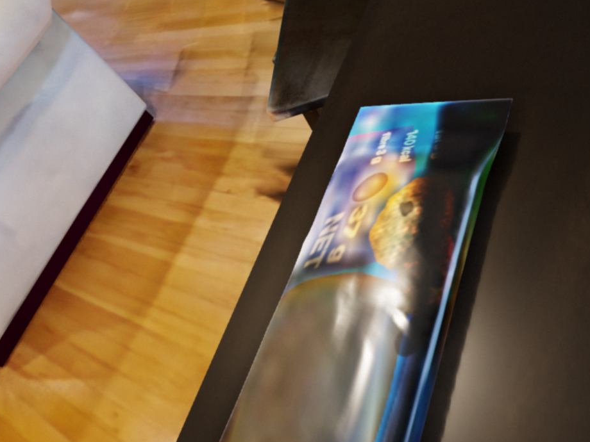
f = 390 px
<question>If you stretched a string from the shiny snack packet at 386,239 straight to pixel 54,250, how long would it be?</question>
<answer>About 1461 mm</answer>
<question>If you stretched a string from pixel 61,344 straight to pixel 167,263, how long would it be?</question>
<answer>About 410 mm</answer>
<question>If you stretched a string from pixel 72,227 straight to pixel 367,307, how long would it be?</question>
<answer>About 1513 mm</answer>
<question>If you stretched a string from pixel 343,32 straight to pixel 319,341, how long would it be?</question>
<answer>About 659 mm</answer>
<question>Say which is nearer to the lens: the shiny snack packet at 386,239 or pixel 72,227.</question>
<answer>The shiny snack packet at 386,239</answer>
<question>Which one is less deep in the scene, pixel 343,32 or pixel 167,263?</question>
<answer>Pixel 343,32</answer>
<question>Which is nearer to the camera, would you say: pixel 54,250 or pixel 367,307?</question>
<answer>Pixel 367,307</answer>
